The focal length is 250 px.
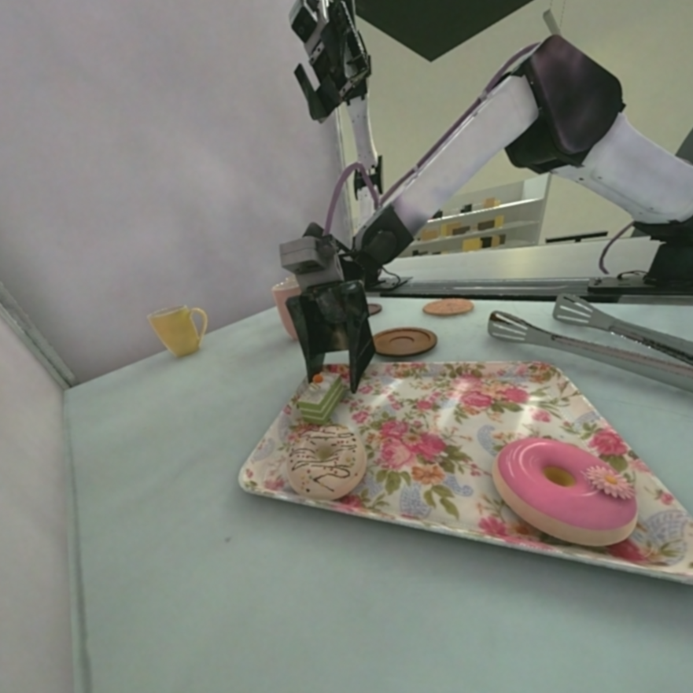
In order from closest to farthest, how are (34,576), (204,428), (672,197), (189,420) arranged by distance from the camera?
1. (34,576)
2. (204,428)
3. (189,420)
4. (672,197)

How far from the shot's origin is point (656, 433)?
0.22 metres

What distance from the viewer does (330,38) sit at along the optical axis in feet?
1.82

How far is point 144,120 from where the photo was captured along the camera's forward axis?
0.59m

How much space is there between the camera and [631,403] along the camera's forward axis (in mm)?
253

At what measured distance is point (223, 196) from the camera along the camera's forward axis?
74.2 cm

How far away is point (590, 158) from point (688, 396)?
29.7 centimetres

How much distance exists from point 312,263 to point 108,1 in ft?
2.59

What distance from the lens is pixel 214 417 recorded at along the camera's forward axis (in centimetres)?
31.7

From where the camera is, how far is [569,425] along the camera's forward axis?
0.762ft

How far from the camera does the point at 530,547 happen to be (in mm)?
137

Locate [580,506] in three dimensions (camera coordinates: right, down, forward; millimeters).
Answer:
(131, 94, 144)

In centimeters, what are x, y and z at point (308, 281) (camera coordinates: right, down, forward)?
(-5.4, -7.5, 31.6)

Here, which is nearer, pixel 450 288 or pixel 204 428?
pixel 204 428

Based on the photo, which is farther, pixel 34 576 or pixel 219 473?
pixel 219 473

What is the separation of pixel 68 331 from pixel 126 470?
48.4 centimetres

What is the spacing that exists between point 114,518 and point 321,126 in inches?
49.17
